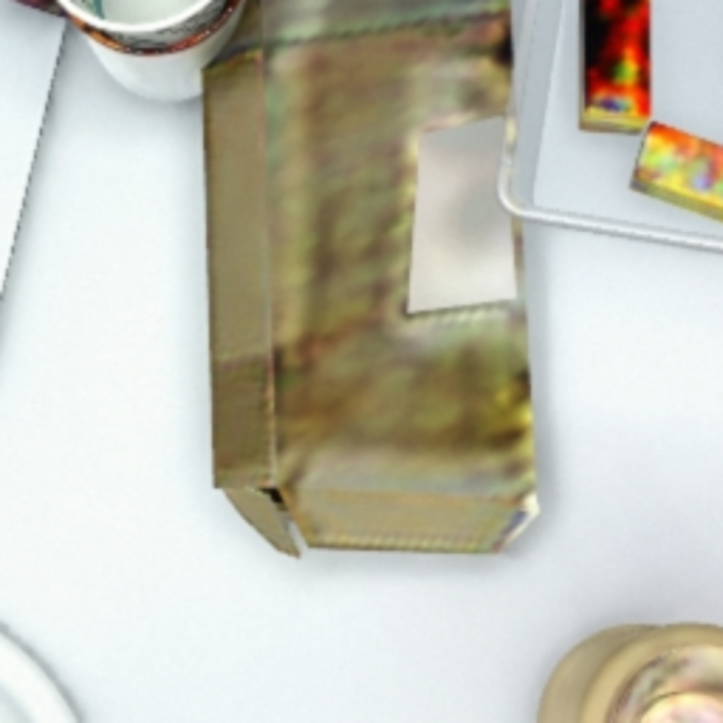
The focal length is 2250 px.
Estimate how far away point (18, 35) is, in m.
1.09
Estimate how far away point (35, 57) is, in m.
1.09
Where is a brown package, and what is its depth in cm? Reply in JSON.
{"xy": [402, 261], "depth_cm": 100.5}
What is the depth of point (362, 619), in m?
1.04
